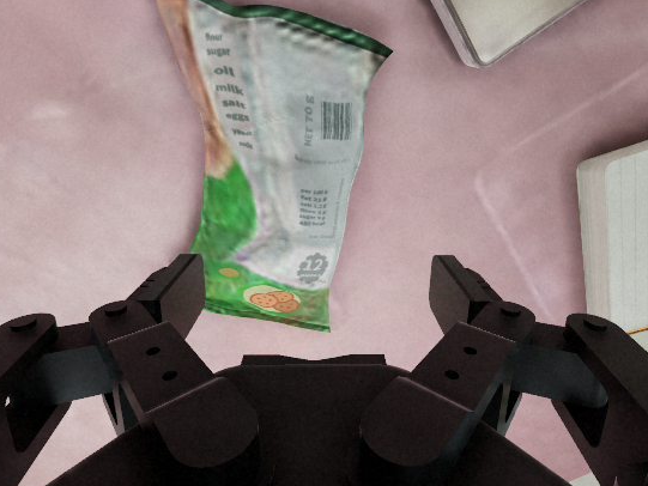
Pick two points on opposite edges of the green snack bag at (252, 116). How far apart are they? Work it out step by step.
Real size ≈ 18.7 cm
Edges: (209, 311), (277, 6)
Size in the image = √((277 − 209)² + (311 − 6)²) = 312 px
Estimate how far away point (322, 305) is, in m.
0.253
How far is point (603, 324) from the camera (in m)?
0.091
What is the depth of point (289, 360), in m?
0.082
